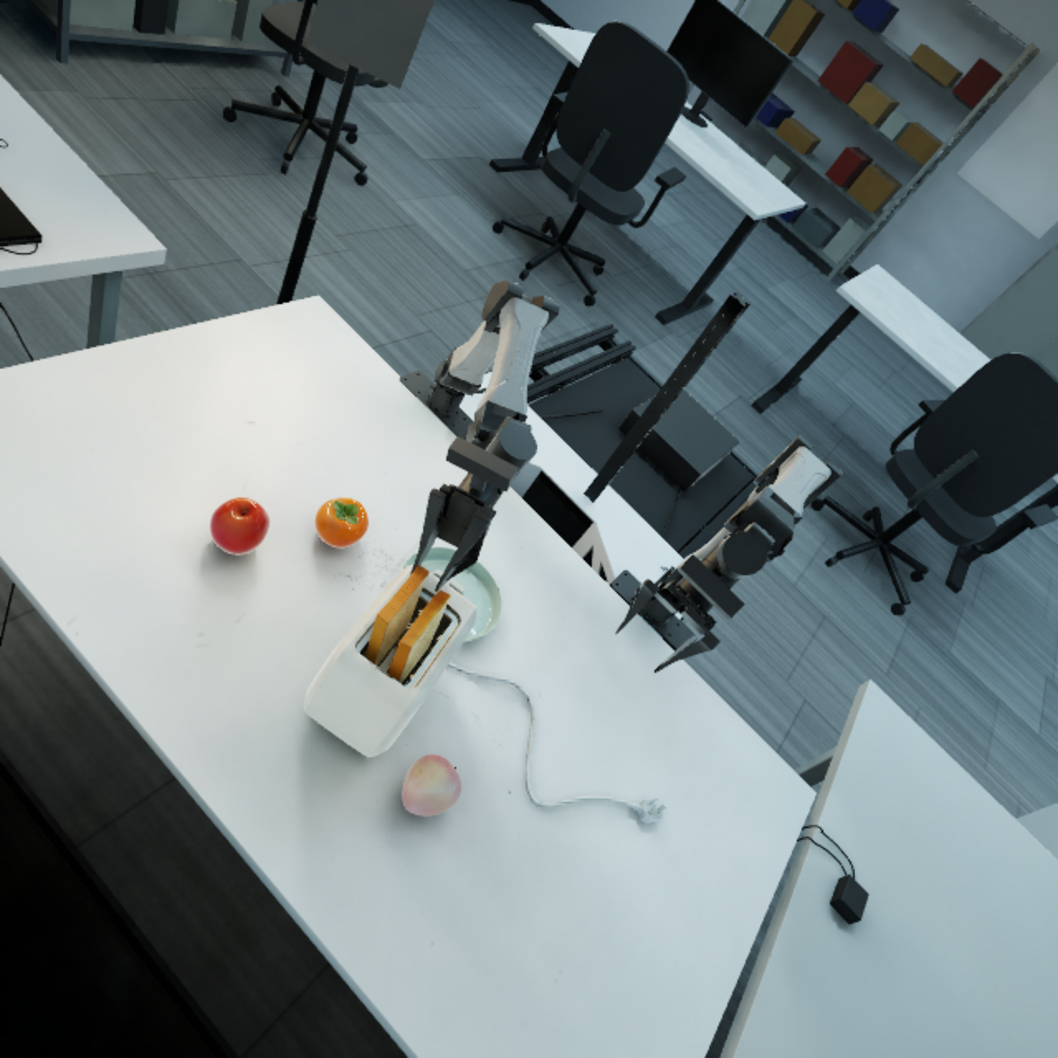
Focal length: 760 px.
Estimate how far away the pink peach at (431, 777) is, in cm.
94.7
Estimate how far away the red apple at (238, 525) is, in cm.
106.9
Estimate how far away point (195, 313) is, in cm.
247.6
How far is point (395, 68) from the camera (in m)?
1.426
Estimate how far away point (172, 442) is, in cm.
119.9
